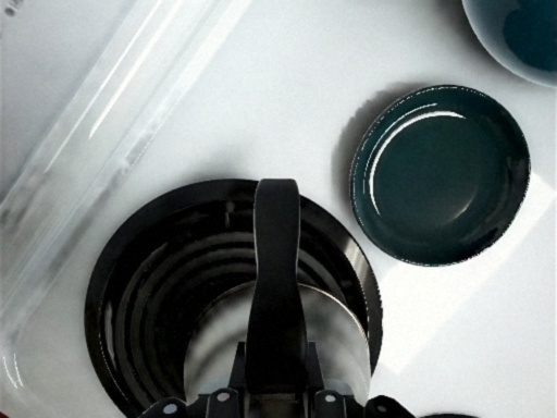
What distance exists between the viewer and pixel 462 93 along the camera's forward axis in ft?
0.76

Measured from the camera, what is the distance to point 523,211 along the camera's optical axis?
0.26 m

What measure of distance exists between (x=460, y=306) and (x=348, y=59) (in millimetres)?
218

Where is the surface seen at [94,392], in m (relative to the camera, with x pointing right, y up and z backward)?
(-0.159, -0.158, -0.284)

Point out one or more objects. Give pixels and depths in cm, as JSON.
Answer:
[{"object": "dark teal small dish", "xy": [416, 169], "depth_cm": 25.3}]

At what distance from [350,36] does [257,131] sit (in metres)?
0.10

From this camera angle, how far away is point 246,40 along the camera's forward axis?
0.24 m

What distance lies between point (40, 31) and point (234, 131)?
151 mm

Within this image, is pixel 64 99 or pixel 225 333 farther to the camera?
pixel 225 333

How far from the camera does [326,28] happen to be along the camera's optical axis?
0.801ft

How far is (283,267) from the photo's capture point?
150 mm

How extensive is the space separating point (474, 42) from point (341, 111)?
0.11 meters

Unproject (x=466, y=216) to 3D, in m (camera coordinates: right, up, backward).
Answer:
(0.146, -0.006, -0.257)

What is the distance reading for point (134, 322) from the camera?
0.862 ft

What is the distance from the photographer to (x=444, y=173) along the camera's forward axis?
253mm

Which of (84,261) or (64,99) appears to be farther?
(84,261)

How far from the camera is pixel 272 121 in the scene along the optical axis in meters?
0.25

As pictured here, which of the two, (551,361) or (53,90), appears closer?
(53,90)
